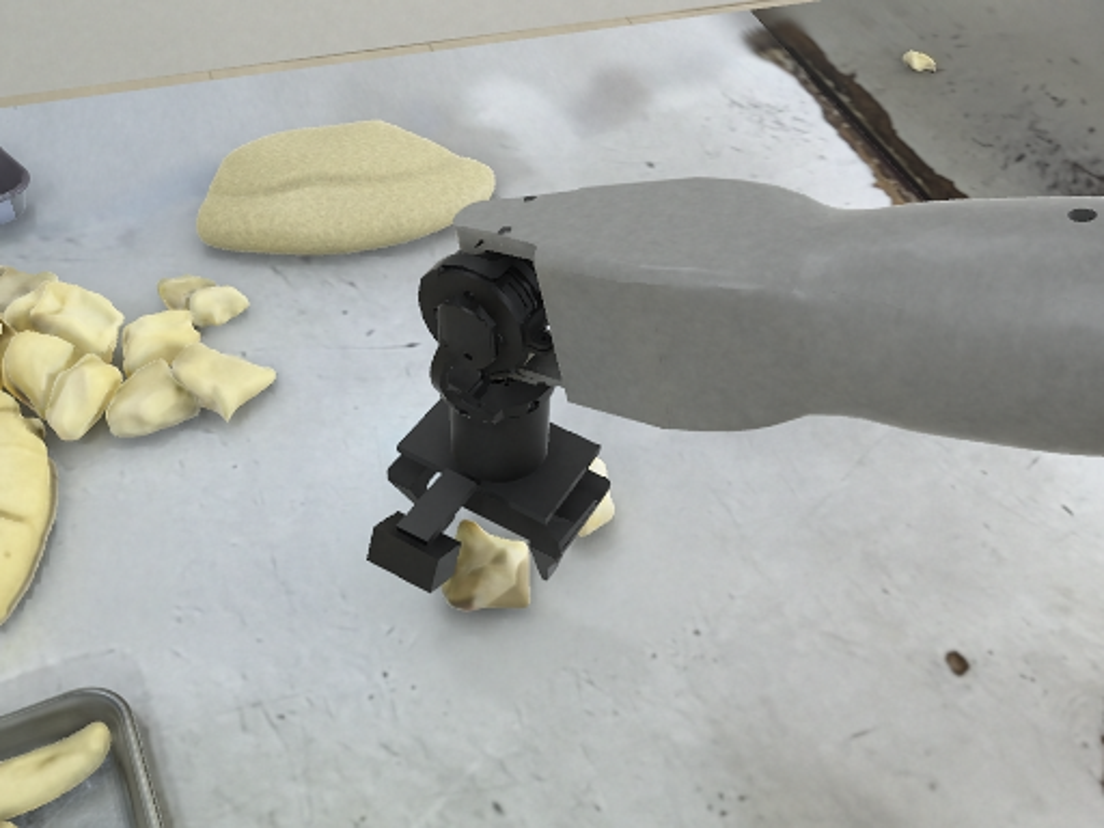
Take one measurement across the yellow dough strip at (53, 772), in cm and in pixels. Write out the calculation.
True size ≈ 2.8 cm
Edge pixels: (43, 748), (62, 793)
Apparent size = √((62 − 43)² + (793 − 748)²) = 49 px
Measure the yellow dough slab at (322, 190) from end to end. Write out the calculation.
True size ≈ 26.4 cm
Edge pixels: (200, 205), (491, 170)
Apparent size = √((491 − 200)² + (205 − 170)²) = 293 px
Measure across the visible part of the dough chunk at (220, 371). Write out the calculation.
True size ≈ 6.3 cm
Edge pixels: (191, 342), (247, 398)
Apparent size = √((247 − 191)² + (398 − 342)²) = 79 px
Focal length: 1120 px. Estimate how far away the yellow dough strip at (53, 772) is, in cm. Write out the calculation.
Distance from the camera = focal length × true size ÷ apparent size = 1120 × 2.8 ÷ 49 = 64.0 cm
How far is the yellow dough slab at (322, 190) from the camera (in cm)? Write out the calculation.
Distance from the camera = focal length × true size ÷ apparent size = 1120 × 26.4 ÷ 293 = 100.9 cm
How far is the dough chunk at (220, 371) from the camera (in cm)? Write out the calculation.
Distance from the camera = focal length × true size ÷ apparent size = 1120 × 6.3 ÷ 79 = 89.3 cm
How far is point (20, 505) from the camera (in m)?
0.755
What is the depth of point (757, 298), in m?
0.467
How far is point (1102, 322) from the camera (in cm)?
41.3
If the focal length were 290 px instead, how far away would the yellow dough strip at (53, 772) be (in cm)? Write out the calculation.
Distance from the camera = focal length × true size ÷ apparent size = 290 × 2.8 ÷ 49 = 16.6 cm
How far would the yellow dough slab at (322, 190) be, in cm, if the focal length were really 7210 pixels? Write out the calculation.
Distance from the camera = focal length × true size ÷ apparent size = 7210 × 26.4 ÷ 293 = 649.6 cm
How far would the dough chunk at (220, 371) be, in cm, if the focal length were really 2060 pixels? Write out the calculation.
Distance from the camera = focal length × true size ÷ apparent size = 2060 × 6.3 ÷ 79 = 164.3 cm
